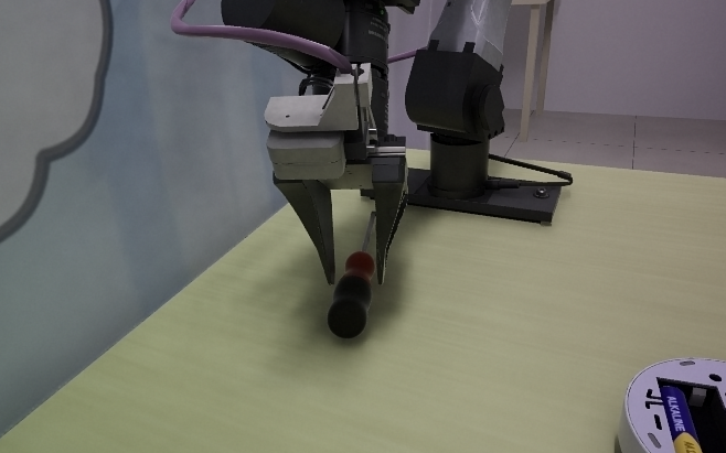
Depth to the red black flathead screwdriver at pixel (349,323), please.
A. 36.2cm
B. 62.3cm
A
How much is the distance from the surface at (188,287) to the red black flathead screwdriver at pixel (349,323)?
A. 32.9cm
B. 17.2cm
B
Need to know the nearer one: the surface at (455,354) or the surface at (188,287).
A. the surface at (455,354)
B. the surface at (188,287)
A
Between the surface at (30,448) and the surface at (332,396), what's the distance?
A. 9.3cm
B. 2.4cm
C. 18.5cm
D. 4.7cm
C
